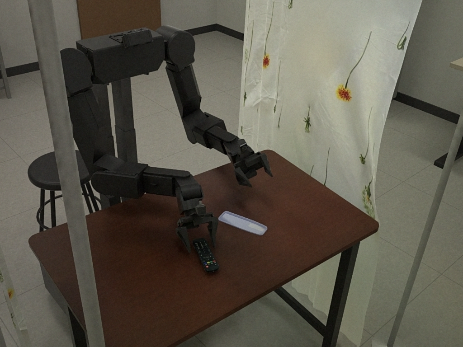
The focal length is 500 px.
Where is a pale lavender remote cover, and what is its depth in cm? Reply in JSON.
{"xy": [241, 221], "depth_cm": 162.2}
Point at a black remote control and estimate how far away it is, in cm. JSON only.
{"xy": [203, 250], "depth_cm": 147.8}
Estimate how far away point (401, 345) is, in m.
2.136
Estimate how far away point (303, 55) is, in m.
1.789
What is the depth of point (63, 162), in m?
0.628
